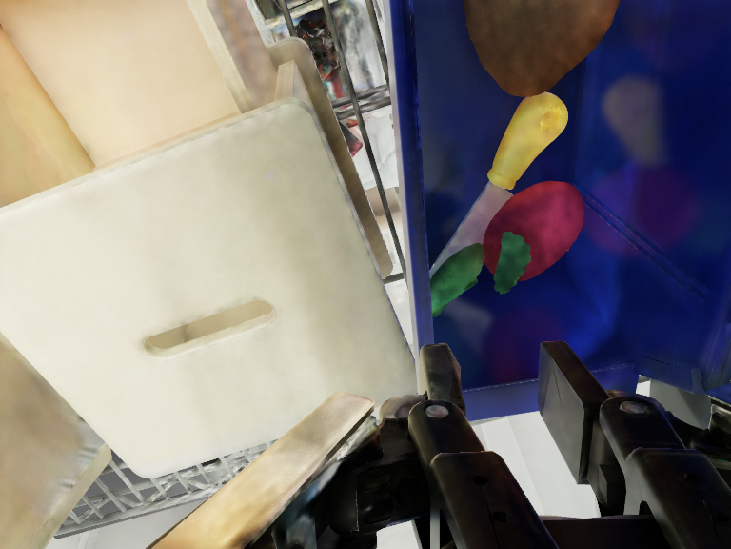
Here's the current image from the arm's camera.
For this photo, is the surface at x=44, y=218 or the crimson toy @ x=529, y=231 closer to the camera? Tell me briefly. Going with the surface at x=44, y=218.
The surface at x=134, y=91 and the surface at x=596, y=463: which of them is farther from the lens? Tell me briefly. Probably the surface at x=134, y=91.
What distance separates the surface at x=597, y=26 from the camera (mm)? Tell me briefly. Estimated at 247 mm.
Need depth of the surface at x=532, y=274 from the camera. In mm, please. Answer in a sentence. Its depth is about 328 mm.
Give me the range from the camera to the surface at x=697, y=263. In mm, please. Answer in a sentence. It's 244 mm away.
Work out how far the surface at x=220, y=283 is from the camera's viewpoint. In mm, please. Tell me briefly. 229 mm from the camera.
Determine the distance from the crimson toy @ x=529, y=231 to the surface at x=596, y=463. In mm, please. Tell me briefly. Around 193 mm, point to point.
